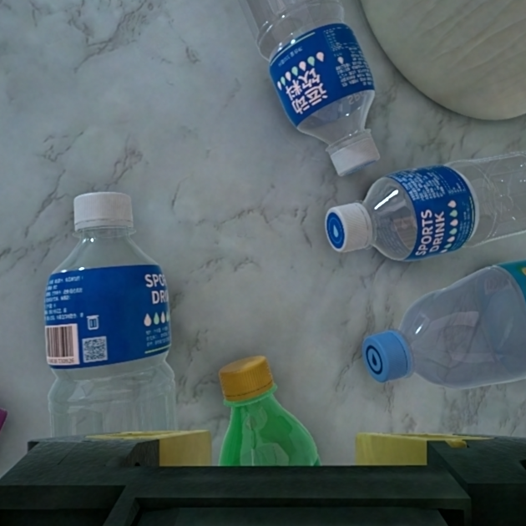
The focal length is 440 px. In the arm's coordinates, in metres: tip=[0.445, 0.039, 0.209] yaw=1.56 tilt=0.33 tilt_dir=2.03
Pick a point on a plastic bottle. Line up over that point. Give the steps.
Plastic bottle: pixel (311, 17)
Where the gripper would land: (211, 373)
Gap right in the image ≈ 0.049 m
Gap up in the image ≈ 0.223 m
Image right, in the arm's axes = (cos(yaw), sin(yaw)) = (cos(1.56), sin(1.56)) = (0.011, 1.000)
Image up, in the arm's axes = (-sin(yaw), cos(yaw)) = (-1.000, 0.011)
Move = gap right × image right + gap up × image up = 0.049 × (0.011, 1.000) + 0.223 × (-1.000, 0.011) = (-0.222, 0.051) m
Target = tip + move = (0.445, 0.039) + (-0.222, 0.051) = (0.223, 0.090) m
Length of the move = √((-0.222)² + 0.051²) = 0.228 m
Lined up before moving (within 0.02 m)? 0.228 ≥ 0.02, so no
